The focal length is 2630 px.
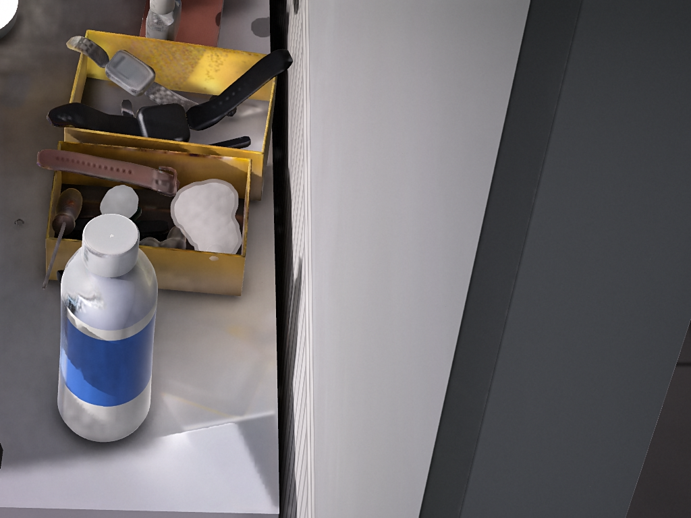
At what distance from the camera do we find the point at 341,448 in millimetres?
1401

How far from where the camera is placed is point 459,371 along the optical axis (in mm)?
1079

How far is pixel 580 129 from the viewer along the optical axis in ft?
2.872

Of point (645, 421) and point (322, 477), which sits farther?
point (322, 477)

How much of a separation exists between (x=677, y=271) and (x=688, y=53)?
0.115 m

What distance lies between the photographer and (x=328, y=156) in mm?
1581

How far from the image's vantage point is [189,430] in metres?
1.842

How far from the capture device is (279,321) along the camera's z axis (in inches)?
81.27

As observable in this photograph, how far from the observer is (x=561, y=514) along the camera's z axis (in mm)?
1063

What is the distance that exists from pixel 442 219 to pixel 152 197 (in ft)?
3.208

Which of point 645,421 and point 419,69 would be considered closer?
point 645,421

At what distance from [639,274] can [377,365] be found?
30.4cm

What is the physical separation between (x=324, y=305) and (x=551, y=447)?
0.544m

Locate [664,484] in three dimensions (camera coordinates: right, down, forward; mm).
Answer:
(358, 253, 2949)

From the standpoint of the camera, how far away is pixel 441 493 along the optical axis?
112.0cm

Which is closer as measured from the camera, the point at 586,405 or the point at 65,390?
the point at 586,405

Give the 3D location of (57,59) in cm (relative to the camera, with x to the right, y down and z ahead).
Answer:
(-22.4, -15.6, 204.5)
